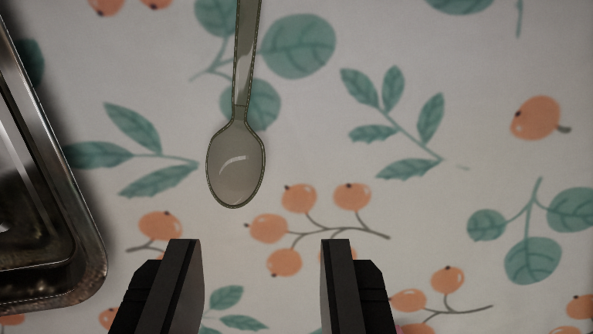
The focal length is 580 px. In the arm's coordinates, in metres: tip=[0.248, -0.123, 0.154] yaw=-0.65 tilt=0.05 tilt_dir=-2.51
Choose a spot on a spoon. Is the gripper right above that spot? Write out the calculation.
Spoon: at (242, 146)
Where the gripper would land: (283, 59)
Offset right in the image ≈ -0.021 m
Offset up in the image ≈ -0.048 m
Image right, in the arm's axes = (cos(yaw), sin(yaw)) = (cos(-0.65), sin(-0.65)) = (0.796, -0.605)
Image up, in the arm's axes = (-sin(yaw), cos(yaw)) = (0.605, 0.796)
Move = offset right × image right + offset up × image up = -0.021 × (0.796, -0.605) + (-0.048) × (0.605, 0.796) = (-0.046, -0.026) m
New position = tip + move = (0.248, -0.123) + (-0.046, -0.026) = (0.202, -0.149) m
Length of the move = √((-0.046)² + (-0.026)²) = 0.053 m
Lined up (within 0.02 m)? 0.053 ≥ 0.02, so no
